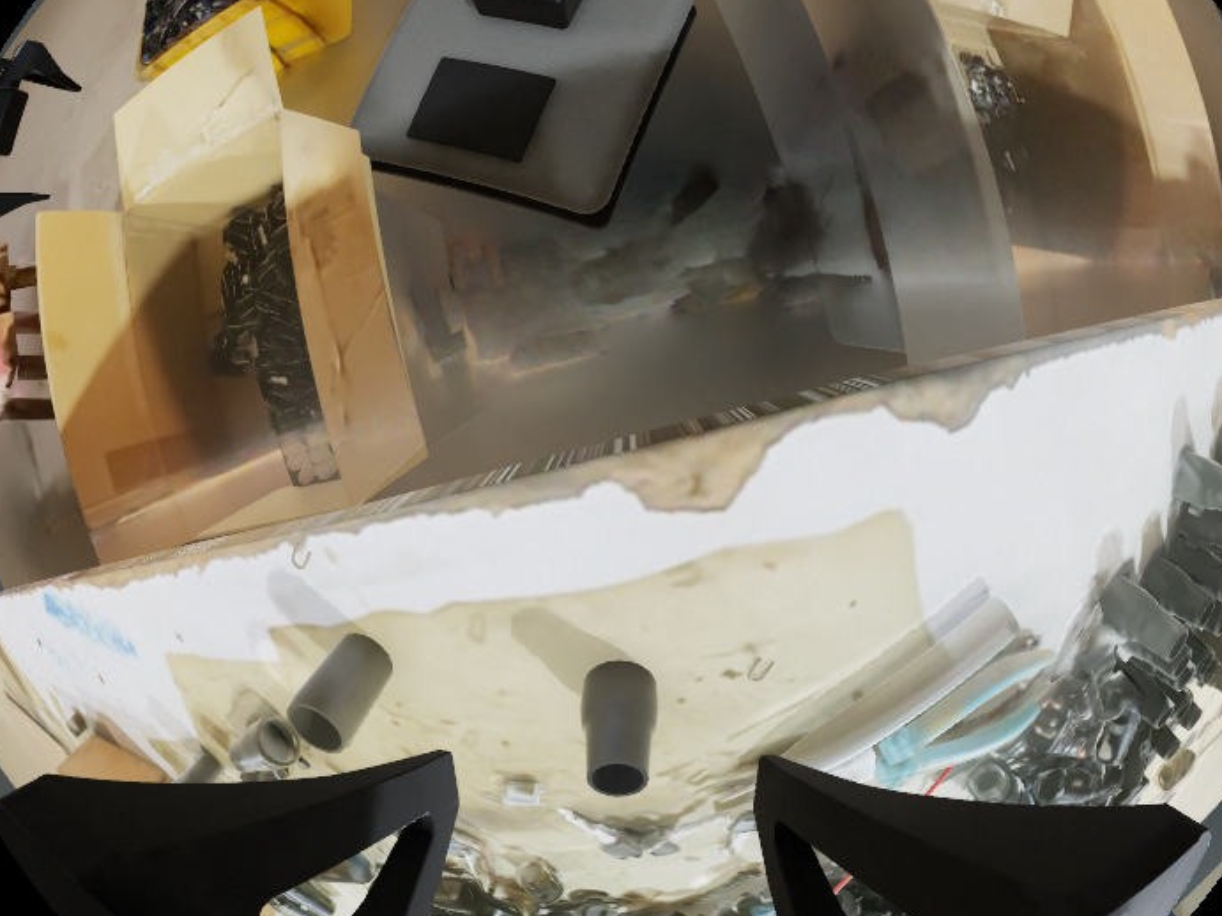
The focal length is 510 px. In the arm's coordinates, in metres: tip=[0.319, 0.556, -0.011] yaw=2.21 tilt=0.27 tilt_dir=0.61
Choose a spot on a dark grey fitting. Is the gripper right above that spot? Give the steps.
Dark grey fitting: at (612, 717)
Spot straight below the gripper: (613, 599)
Gap right in the image ~ 0.000 m
Gap up in the image ~ -0.027 m
Image right, in the arm's axes = (cos(yaw), sin(yaw)) = (cos(2.21), sin(2.21)) = (-0.597, 0.803)
Image up, in the arm's axes = (-sin(yaw), cos(yaw)) = (-0.803, -0.597)
Move = gap right * image right + gap up * image up = 0.000 * (-0.597, 0.803) + (-0.027) * (-0.803, -0.597) = (0.022, 0.016) m
Goal = tip + move = (0.319, 0.556) + (0.022, 0.016) = (0.341, 0.572) m
Length of the move = sqrt(0.022**2 + 0.016**2) = 0.027 m
Lined up (within 0.02 m)? 0.027 >= 0.02, so no
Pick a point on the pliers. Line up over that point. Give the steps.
Pliers: at (904, 743)
Spot straight below the gripper: (613, 599)
Gap right in the image ~ 0.117 m
Gap up in the image ~ -0.072 m
Image right, in the arm's axes = (cos(yaw), sin(yaw)) = (cos(2.21), sin(2.21)) = (-0.597, 0.803)
Image up, in the arm's axes = (-sin(yaw), cos(yaw)) = (-0.803, -0.597)
Move = gap right * image right + gap up * image up = 0.117 * (-0.597, 0.803) + (-0.072) * (-0.803, -0.597) = (-0.012, 0.137) m
Goal = tip + move = (0.319, 0.556) + (-0.012, 0.137) = (0.307, 0.693) m
Length of the move = sqrt((-0.012)**2 + 0.137**2) = 0.138 m
Lined up before the move (within 0.02 m)? 0.138 >= 0.02, so no
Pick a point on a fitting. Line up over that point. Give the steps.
Fitting: at (1148, 628)
Spot straight below the gripper: (613, 599)
Gap right in the image ~ 0.234 m
Gap up in the image ~ -0.026 m
Image right, in the arm's axes = (cos(yaw), sin(yaw)) = (cos(2.21), sin(2.21)) = (-0.597, 0.803)
Image up, in the arm's axes = (-sin(yaw), cos(yaw)) = (-0.803, -0.597)
Move = gap right * image right + gap up * image up = 0.234 * (-0.597, 0.803) + (-0.026) * (-0.803, -0.597) = (-0.119, 0.203) m
Goal = tip + move = (0.319, 0.556) + (-0.119, 0.203) = (0.200, 0.759) m
Length of the move = sqrt((-0.119)**2 + 0.203**2) = 0.235 m
Lined up before the move (within 0.02 m)? 0.235 >= 0.02, so no
